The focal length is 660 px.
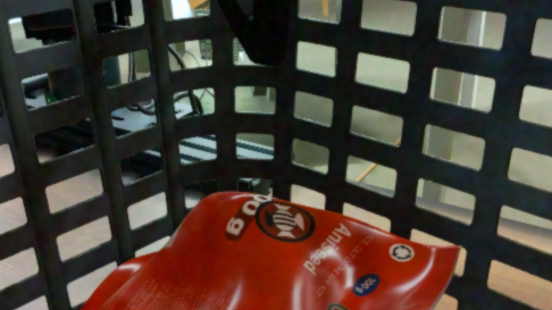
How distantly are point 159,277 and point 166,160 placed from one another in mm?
83

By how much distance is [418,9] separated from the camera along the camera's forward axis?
25.1 cm

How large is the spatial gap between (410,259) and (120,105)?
140 millimetres

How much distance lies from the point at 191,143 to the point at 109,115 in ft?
0.813

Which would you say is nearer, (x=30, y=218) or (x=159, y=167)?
(x=30, y=218)

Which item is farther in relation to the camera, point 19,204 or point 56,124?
point 19,204

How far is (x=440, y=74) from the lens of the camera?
1.569 meters

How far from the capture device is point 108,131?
0.279 metres

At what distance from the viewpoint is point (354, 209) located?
1.524 ft

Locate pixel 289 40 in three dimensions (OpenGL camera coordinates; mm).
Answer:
(6, 51, -296)

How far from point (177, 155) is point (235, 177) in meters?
0.031

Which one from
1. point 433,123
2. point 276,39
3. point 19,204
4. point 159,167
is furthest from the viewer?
point 159,167

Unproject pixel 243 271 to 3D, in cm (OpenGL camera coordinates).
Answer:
(-1.0, -3.7, -20.6)

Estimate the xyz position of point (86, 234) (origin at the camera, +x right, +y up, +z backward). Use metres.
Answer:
(-0.128, -0.054, -0.436)

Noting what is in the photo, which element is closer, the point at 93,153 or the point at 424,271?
the point at 424,271

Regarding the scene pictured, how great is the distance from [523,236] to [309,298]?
0.892ft

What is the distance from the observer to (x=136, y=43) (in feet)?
0.926

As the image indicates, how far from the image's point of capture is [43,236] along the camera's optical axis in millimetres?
265

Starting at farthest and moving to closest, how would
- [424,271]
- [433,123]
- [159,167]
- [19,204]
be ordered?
1. [159,167]
2. [19,204]
3. [433,123]
4. [424,271]

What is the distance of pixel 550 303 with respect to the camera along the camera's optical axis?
1.193 ft

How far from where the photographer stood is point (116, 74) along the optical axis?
56.4 cm

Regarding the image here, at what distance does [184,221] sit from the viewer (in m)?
0.242

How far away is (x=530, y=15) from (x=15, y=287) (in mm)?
219
